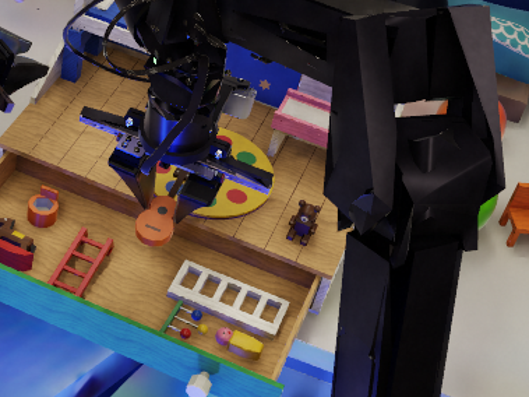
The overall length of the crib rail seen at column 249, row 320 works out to 10.3 cm.
